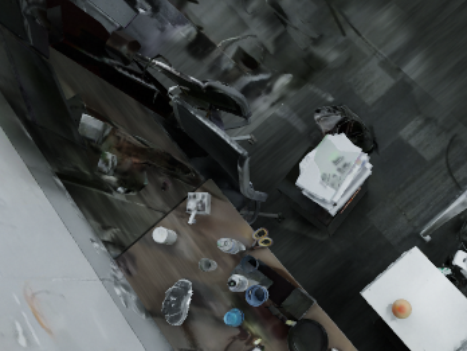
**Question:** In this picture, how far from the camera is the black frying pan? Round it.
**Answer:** 1.7 m.

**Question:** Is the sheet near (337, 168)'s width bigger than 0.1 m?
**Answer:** Yep.

